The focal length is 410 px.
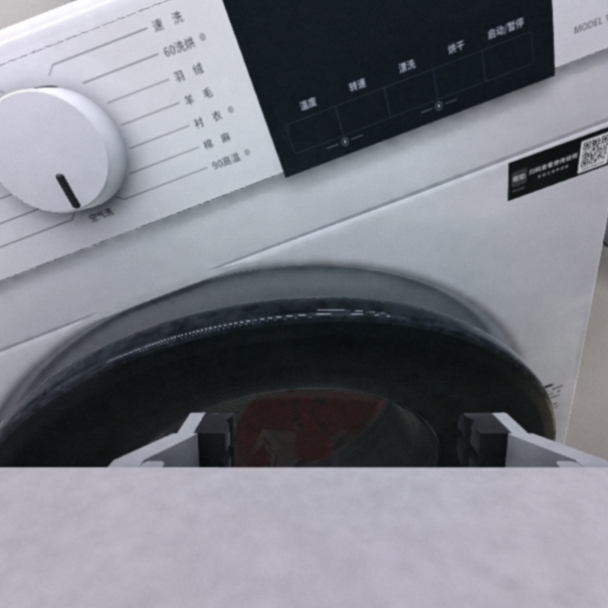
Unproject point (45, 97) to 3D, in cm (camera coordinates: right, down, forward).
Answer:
(-10.8, -8.6, 17.3)

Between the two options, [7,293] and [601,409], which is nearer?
[7,293]

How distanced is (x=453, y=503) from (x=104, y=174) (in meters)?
0.190

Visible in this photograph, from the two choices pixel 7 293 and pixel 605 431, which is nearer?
pixel 7 293

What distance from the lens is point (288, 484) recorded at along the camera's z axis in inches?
3.27

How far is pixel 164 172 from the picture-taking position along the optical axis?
211mm

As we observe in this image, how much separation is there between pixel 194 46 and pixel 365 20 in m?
0.081

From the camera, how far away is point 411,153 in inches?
8.97

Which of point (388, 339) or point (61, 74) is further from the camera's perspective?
point (388, 339)

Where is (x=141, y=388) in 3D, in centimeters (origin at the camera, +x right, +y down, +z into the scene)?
(-9.1, 4.7, 23.3)

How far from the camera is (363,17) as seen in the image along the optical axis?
0.637 ft

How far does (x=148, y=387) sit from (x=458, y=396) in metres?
0.207

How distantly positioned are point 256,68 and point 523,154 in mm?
159

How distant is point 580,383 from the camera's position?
0.882 m

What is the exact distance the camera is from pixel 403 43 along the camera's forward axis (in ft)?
0.658

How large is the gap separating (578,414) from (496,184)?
794 millimetres

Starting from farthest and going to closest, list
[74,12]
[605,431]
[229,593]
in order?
[605,431] → [74,12] → [229,593]

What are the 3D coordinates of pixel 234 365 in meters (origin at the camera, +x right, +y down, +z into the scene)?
(-0.039, 0.035, 0.234)

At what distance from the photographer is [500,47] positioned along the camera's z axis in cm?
20.7

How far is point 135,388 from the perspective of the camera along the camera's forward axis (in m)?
0.231

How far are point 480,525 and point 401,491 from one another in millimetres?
15

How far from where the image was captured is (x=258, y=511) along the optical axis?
76 mm

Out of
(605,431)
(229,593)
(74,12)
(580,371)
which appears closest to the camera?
(229,593)
